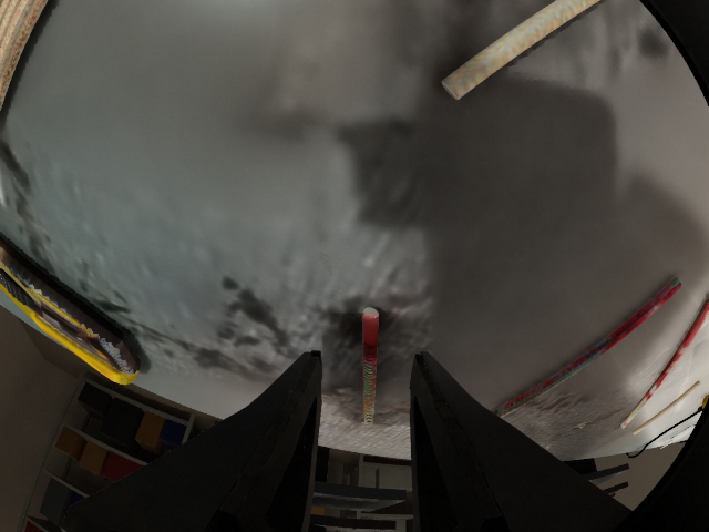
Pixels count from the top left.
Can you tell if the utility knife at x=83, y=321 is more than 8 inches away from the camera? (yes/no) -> No
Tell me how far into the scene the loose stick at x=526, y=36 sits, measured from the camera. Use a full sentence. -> From the lens, the loose stick at x=526, y=36 is about 1.7 inches away.
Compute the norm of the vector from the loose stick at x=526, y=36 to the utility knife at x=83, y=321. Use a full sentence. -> distance from the loose stick at x=526, y=36 to the utility knife at x=83, y=321 is roughly 6.9 inches
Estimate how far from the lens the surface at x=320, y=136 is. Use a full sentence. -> From the lens, the surface at x=320, y=136 is about 2.6 inches away.
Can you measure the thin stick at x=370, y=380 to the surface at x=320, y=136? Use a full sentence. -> The thin stick at x=370, y=380 and the surface at x=320, y=136 sit about 3.5 inches from each other.
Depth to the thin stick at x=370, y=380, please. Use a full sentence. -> From the look of it, the thin stick at x=370, y=380 is 4.5 inches from the camera.
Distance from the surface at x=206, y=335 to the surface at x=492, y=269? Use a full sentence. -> A string stretched from the surface at x=492, y=269 to the surface at x=206, y=335 would measure 4.1 inches.
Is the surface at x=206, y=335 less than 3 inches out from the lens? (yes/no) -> No
